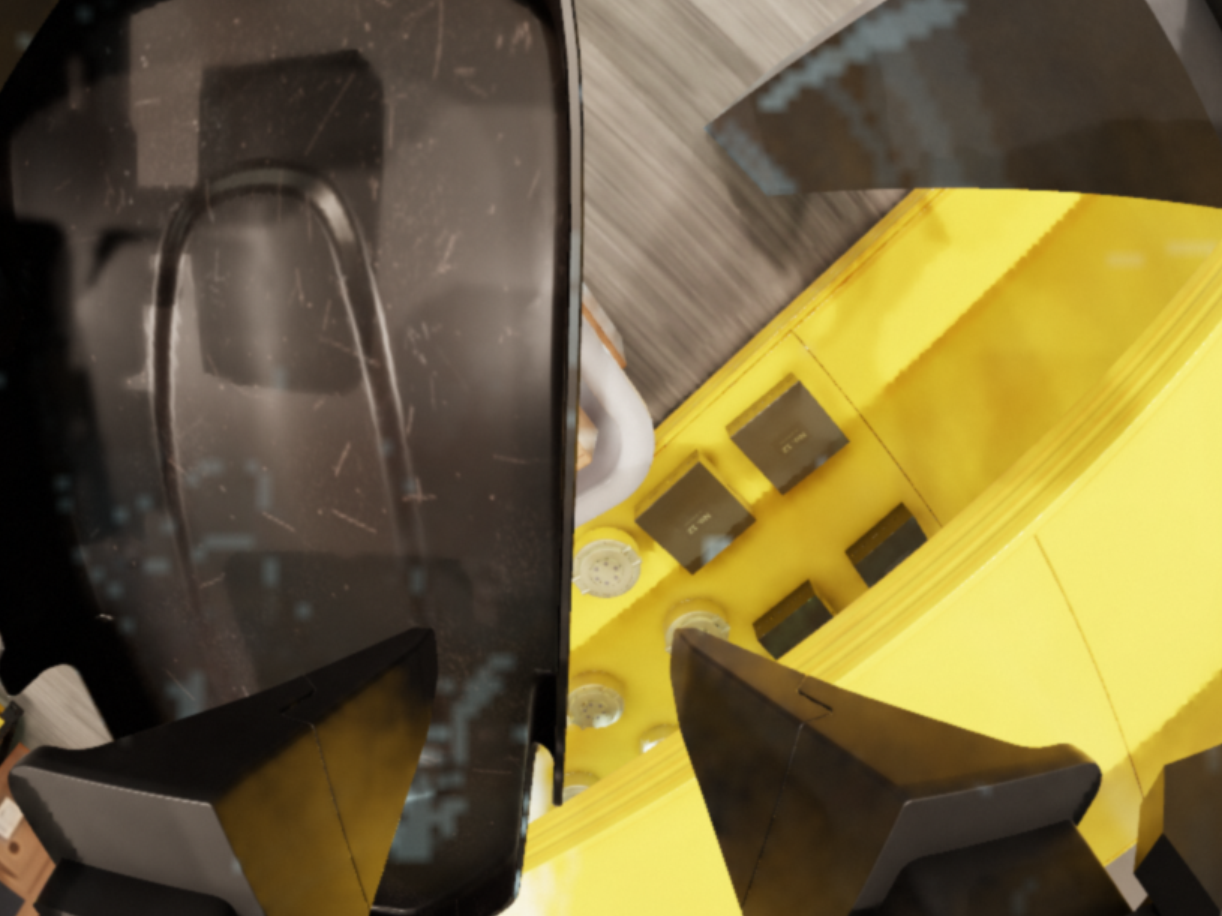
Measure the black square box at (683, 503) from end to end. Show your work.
Actual span ≈ 12.5 cm
Opposite edges: (661, 479), (725, 548)
Apparent span = √((725 - 661)² + (548 - 479)²) = 94 px
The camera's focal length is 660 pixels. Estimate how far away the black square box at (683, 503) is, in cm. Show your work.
Distance = focal length · actual span / apparent span = 660 · 12.5 / 94 = 87.8 cm
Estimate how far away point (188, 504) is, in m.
0.15
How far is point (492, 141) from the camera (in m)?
0.10
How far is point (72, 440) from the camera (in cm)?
13.5
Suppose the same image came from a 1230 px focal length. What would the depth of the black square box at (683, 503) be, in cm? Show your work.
Distance = focal length · actual span / apparent span = 1230 · 12.5 / 94 = 163.6 cm
